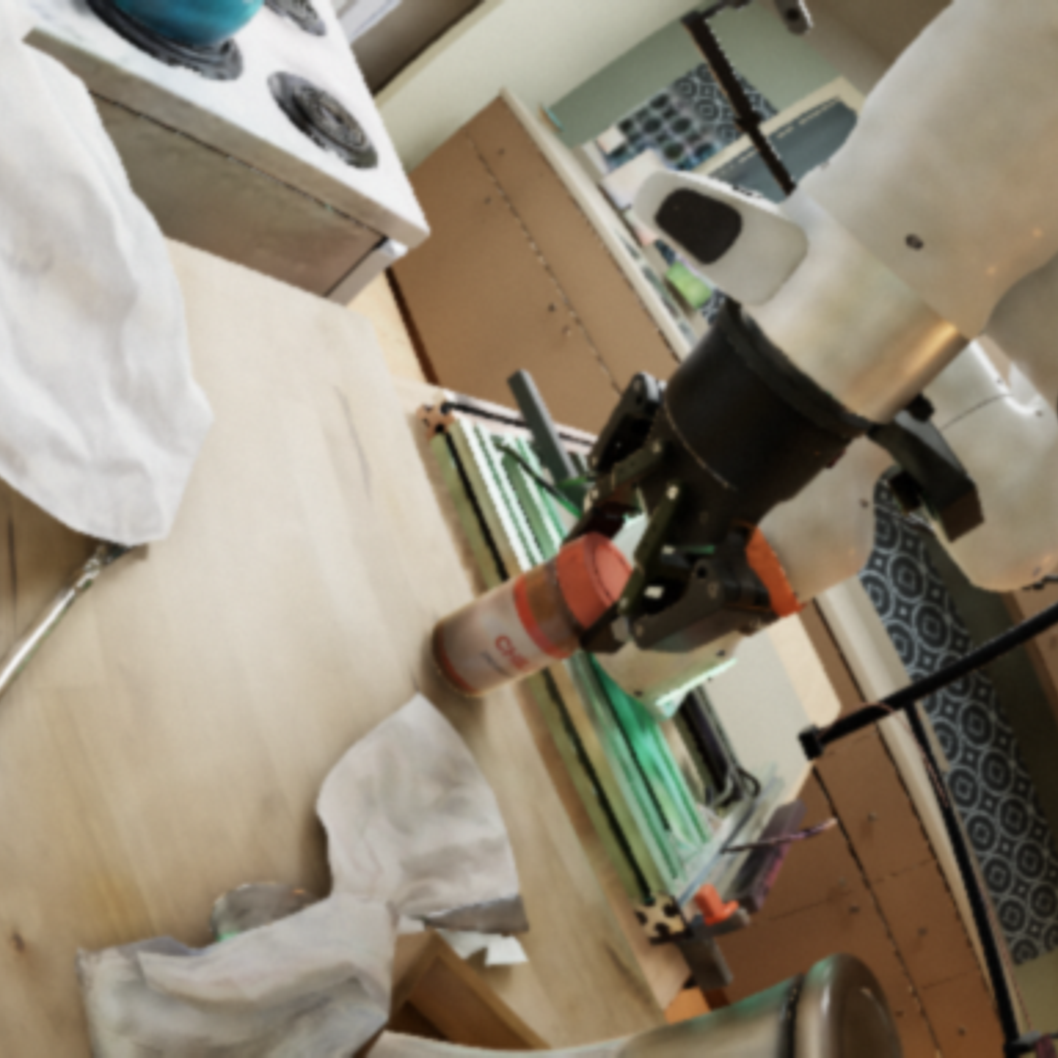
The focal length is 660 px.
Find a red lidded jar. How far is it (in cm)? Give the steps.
Position in the image: (513, 648)
Edge pixels: (487, 592), (528, 674)
Size in the image = √((528 − 487)² + (674 − 592)²) = 92 px
Actual size ≈ 5.0 cm
Depth = focal length × actual size / size in the image = 660 × 5.0 / 92 = 35.9 cm
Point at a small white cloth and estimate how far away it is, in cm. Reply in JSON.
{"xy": [417, 861], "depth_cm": 27.9}
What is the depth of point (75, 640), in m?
0.200
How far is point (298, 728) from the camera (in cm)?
27.2
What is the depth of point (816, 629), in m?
1.754
